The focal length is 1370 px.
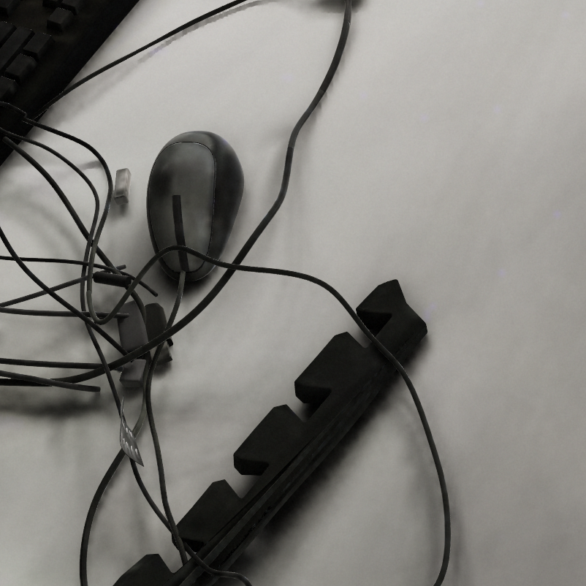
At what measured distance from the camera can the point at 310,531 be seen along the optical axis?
747mm

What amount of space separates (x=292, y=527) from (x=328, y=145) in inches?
11.34

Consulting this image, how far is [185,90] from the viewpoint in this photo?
1.002 m

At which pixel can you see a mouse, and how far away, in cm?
(180,185), 88.3 cm

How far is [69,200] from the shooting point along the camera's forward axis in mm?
963

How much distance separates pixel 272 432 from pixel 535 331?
6.38 inches

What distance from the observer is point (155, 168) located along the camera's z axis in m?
0.900

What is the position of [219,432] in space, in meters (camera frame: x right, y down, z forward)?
(-0.043, 0.082, 0.804)

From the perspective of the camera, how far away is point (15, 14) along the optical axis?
42.09 inches

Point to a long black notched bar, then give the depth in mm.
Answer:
(276, 451), 762 mm

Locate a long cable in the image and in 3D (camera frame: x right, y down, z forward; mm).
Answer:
(248,248), at (-27, -27, 829)

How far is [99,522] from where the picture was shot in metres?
0.789

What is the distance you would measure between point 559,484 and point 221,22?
48.2cm

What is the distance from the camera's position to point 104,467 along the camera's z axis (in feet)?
2.663

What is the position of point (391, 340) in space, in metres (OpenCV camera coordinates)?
(0.057, 0.028, 0.795)

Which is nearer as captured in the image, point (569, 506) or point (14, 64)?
point (569, 506)

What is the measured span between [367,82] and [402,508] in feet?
1.112

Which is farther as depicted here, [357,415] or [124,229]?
[124,229]

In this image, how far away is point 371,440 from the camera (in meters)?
0.772

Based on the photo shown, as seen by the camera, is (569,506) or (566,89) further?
(566,89)
